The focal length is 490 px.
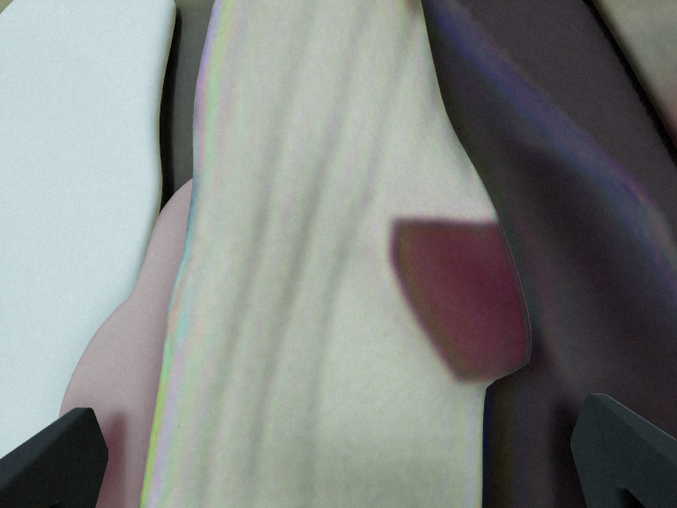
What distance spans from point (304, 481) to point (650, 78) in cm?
10.9

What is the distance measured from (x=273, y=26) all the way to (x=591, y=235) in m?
0.077

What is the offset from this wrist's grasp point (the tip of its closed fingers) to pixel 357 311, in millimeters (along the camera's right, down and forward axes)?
(4, -20, 5)

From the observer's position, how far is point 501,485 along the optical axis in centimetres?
10.8

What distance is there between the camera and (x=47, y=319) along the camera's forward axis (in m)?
0.124

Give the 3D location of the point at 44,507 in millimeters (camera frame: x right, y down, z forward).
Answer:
(-45, 38, 75)

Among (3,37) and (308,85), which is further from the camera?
(3,37)

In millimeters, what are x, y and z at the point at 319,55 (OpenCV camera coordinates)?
(-3, -35, 88)

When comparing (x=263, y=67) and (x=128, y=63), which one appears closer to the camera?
(x=263, y=67)

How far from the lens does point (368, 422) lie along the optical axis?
0.102 meters

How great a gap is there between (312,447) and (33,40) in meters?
0.117

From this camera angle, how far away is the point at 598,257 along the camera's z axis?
10.5cm

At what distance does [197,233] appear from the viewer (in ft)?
0.285

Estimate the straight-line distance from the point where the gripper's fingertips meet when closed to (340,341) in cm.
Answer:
1.6

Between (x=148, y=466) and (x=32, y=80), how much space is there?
96 millimetres

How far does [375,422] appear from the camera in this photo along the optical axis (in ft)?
0.336

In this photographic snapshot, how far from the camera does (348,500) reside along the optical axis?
103 mm

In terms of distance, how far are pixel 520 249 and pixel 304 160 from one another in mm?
51

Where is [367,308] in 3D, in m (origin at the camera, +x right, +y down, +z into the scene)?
(0.006, 0.011, 0.098)

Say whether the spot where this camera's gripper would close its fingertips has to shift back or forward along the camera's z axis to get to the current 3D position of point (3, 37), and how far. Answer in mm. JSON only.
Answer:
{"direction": "forward", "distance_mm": 31}

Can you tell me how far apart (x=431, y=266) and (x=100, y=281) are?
0.080 meters

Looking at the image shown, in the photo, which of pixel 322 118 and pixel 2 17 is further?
pixel 2 17

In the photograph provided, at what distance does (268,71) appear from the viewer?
86 millimetres

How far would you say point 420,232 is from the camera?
0.316ft

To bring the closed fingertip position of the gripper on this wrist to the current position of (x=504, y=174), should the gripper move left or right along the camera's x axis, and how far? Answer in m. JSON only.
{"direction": "right", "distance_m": 0.036}
